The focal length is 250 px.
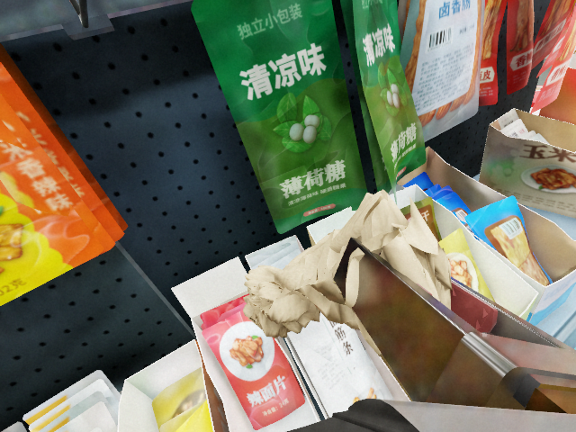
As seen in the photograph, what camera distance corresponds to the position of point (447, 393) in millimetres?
35

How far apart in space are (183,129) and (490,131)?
0.555 meters

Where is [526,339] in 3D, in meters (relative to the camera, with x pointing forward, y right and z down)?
(0.072, 0.070, 0.036)

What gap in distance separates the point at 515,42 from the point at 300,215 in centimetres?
41.0

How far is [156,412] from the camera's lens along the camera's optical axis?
0.282 m

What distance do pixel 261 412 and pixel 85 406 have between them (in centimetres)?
18.3

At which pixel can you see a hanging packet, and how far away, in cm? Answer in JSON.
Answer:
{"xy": [451, 67], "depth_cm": 31.5}

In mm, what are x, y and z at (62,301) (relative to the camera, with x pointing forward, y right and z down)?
(267, -245, 92)

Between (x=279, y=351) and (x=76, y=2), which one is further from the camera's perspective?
(x=279, y=351)

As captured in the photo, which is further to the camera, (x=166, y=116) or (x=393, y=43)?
(x=393, y=43)

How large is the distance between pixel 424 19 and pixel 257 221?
0.320 meters

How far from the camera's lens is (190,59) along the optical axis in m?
0.249

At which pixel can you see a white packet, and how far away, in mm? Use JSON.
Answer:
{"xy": [359, 381], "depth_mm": 269}

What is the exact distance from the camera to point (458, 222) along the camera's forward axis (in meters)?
0.327

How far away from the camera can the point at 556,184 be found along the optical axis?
43.4cm

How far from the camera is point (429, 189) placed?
428 mm

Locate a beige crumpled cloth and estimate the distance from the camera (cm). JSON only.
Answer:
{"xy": [380, 229], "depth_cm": 10.9}

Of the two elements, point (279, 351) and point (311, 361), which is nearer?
point (311, 361)

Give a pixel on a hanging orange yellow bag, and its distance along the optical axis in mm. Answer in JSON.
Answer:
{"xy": [54, 191], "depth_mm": 195}

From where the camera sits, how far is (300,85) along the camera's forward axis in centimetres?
25.0

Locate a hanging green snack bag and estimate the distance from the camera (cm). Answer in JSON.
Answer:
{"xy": [407, 148], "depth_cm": 33.8}

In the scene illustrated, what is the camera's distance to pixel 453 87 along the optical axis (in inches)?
13.04
